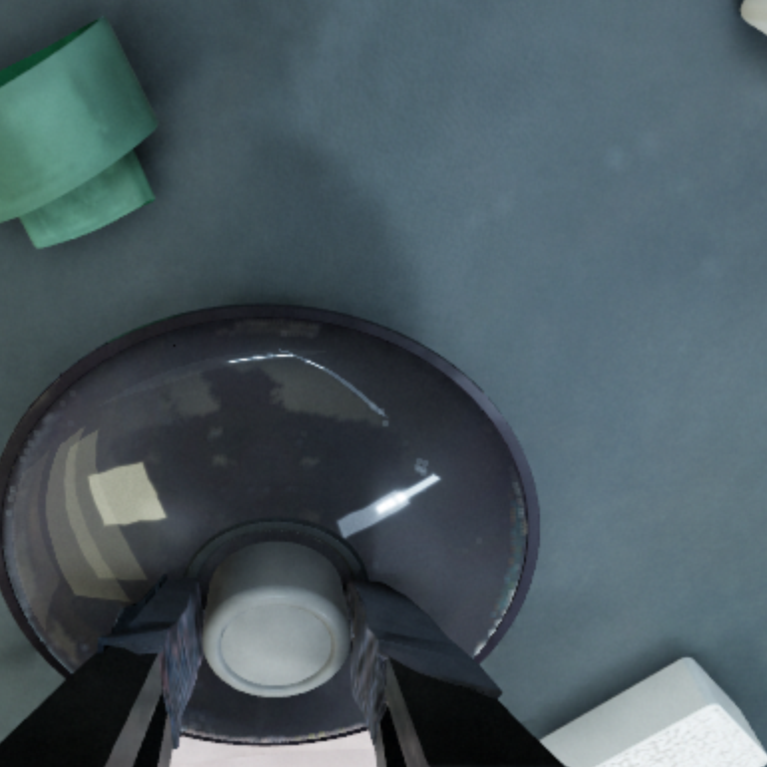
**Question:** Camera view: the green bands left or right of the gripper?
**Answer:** left

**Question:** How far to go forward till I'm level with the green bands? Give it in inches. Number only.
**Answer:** 1.4

